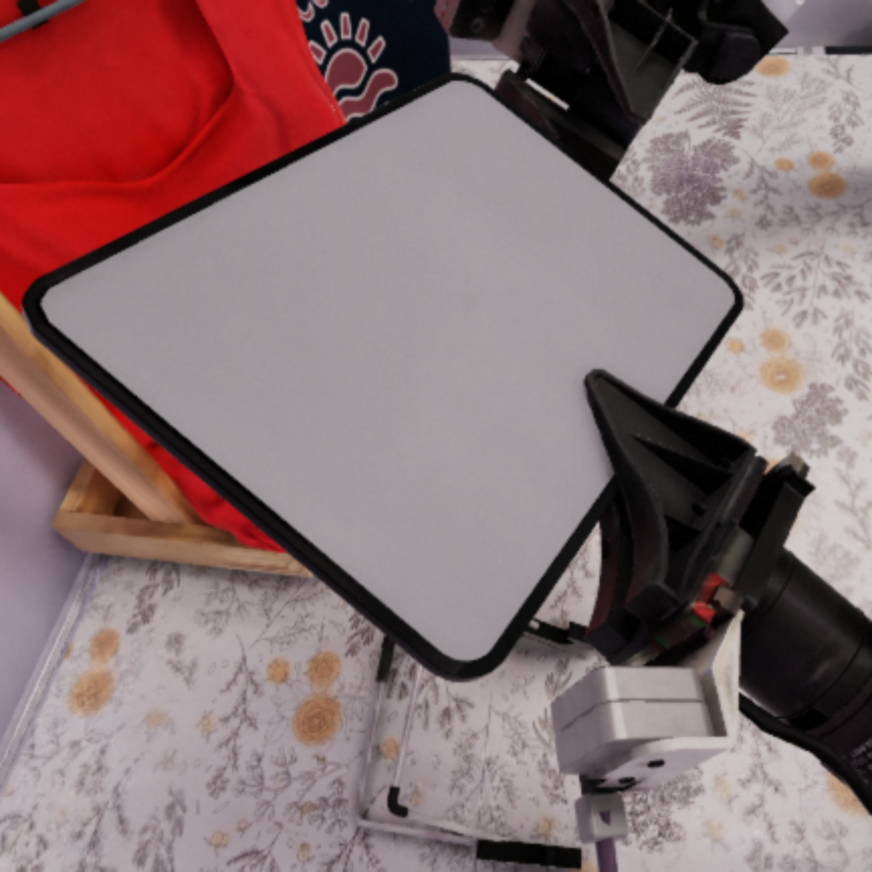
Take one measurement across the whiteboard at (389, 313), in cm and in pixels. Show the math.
Actual size ≈ 21.3 cm
Edges: (232, 181), (611, 500)
Size in pixels = √((611 − 232)² + (500 − 181)²) = 495 px
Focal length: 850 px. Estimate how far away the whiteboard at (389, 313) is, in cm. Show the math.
Distance = focal length × actual size ÷ size in pixels = 850 × 21.3 ÷ 495 = 36.6 cm
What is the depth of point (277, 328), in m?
0.333
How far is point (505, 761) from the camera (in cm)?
64.1
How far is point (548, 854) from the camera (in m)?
0.567
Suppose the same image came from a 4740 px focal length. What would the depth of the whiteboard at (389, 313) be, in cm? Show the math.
Distance = focal length × actual size ÷ size in pixels = 4740 × 21.3 ÷ 495 = 204.0 cm
